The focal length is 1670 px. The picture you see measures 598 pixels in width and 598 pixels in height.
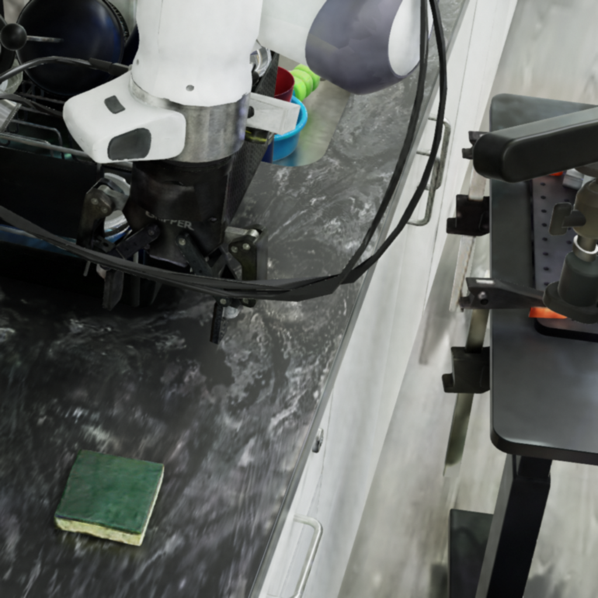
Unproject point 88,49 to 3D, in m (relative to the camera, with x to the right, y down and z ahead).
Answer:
(-0.198, -0.234, 1.568)

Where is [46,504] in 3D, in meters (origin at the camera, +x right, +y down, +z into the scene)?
(-0.204, 0.166, 1.347)

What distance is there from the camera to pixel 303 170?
1750 mm

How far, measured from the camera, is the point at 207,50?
1147mm

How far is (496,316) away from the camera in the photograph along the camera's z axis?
164.9cm

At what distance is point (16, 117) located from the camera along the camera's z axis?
5.312ft

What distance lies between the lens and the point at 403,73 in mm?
1196

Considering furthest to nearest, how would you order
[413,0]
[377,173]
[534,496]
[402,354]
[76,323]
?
[402,354] > [534,496] > [377,173] > [76,323] > [413,0]

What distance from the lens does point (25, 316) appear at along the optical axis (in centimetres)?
152.6

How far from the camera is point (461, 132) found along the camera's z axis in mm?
2728

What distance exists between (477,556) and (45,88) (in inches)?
42.40

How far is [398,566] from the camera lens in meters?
2.501

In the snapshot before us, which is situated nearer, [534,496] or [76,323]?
[76,323]

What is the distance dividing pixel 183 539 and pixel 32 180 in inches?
14.16

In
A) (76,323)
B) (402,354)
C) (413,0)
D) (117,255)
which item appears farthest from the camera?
(402,354)

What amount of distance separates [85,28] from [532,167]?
684 mm

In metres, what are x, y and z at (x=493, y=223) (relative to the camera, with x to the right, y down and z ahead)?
(0.206, -0.080, 1.770)

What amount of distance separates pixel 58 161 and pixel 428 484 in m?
1.326

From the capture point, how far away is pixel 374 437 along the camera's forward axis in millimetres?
2308

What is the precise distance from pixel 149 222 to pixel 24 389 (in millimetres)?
259

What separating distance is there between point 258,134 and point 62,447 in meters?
0.321

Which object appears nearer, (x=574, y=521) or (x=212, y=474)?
(x=212, y=474)

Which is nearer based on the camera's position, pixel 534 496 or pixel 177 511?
pixel 177 511
